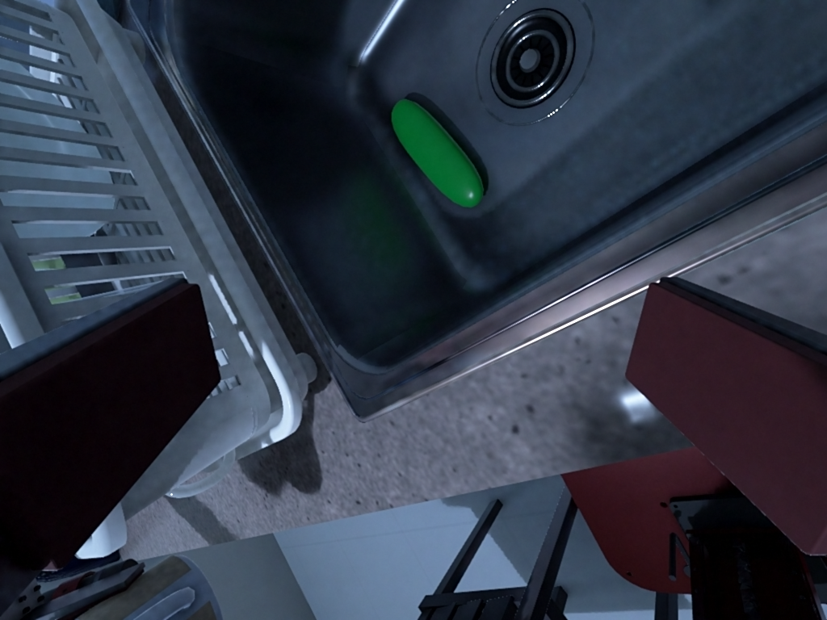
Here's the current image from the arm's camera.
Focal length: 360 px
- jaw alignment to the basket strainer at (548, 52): right: 13.3 cm, then up: 13.1 cm
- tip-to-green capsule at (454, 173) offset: right: 4.8 cm, then up: 2.3 cm, then forward: 33.7 cm
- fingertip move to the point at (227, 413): left: 12.6 cm, then down: 12.4 cm, then forward: 13.2 cm
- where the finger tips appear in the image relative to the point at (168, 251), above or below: below
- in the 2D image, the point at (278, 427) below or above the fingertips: below
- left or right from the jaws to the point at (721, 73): right
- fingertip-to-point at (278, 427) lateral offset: left: 10.2 cm
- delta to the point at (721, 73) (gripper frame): right: 23.7 cm, then up: 9.7 cm, then forward: 24.6 cm
